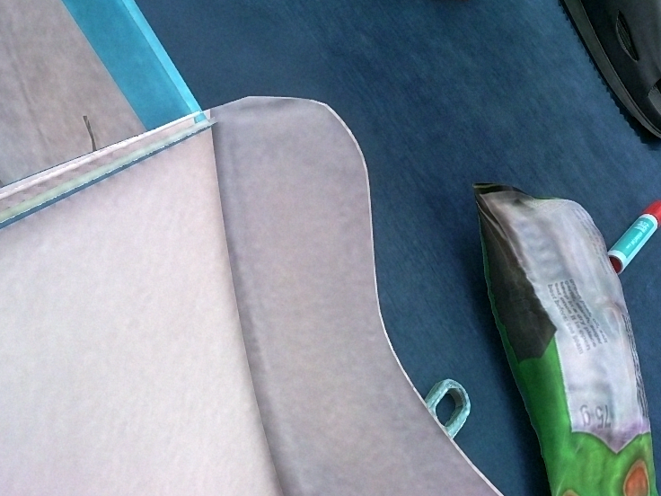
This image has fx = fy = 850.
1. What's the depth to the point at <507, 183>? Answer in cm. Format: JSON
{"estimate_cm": 54.0}
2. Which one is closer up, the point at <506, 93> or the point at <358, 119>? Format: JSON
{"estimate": "point at <358, 119>"}
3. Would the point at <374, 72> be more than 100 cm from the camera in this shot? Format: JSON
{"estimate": false}
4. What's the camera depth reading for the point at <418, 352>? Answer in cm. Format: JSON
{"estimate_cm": 40.2}
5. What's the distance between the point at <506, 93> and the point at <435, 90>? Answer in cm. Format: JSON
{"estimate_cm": 9.4}
